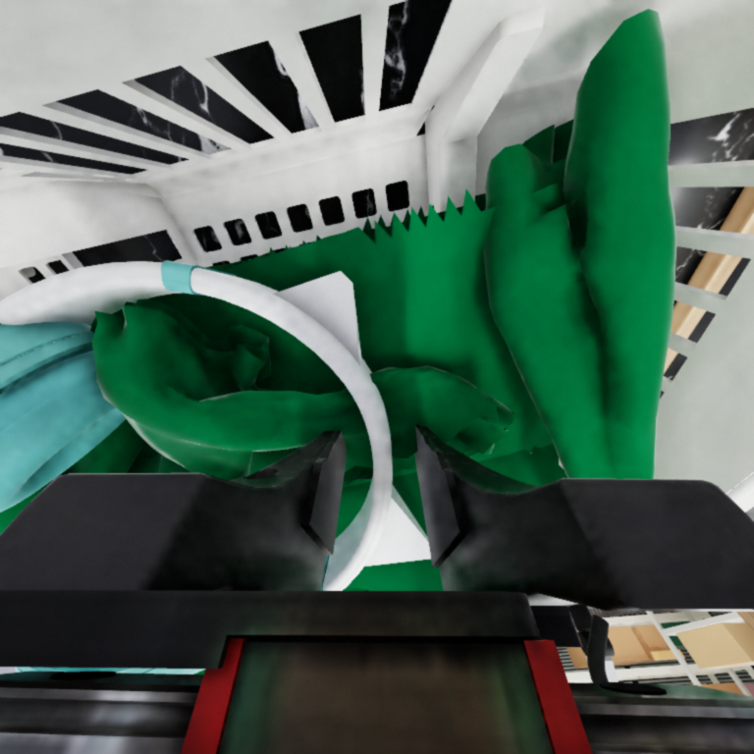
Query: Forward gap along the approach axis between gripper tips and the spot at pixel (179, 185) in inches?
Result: 4 inches.
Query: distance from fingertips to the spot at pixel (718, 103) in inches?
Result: 7 inches.
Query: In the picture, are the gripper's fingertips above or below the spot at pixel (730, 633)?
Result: Above.
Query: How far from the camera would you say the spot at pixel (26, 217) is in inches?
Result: 4 inches.
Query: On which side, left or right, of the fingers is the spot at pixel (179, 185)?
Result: Left.
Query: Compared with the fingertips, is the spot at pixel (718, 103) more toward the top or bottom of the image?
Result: Top.
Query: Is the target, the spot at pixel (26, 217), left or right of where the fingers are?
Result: Left.
